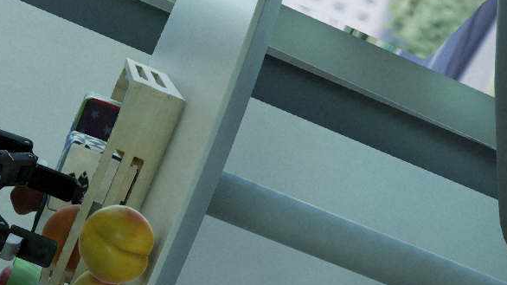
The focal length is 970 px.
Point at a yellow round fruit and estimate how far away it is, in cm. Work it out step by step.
Location: (116, 244)
Edges: (103, 281), (126, 206)
Apparent size = √((126 - 103)² + (281 - 206)²) = 78 px
Real size ≈ 6.1 cm
Distance from the camera = focal length · real size / apparent size = 970 · 6.1 / 78 = 75.9 cm
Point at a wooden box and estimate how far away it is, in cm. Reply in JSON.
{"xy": [132, 133], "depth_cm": 94.2}
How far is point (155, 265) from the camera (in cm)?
73.5
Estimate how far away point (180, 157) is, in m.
0.832
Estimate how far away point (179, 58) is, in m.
1.162
